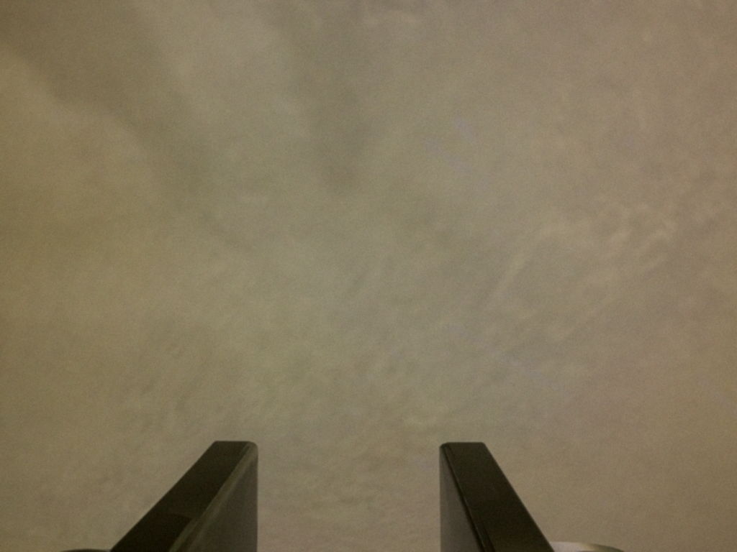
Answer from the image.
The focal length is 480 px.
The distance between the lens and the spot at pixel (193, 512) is 56 millimetres.
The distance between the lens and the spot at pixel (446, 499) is 73 millimetres.
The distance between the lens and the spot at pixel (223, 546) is 61 millimetres.
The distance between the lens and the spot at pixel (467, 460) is 73 millimetres.
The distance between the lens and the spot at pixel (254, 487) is 79 millimetres.
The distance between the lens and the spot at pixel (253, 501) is 79 millimetres.
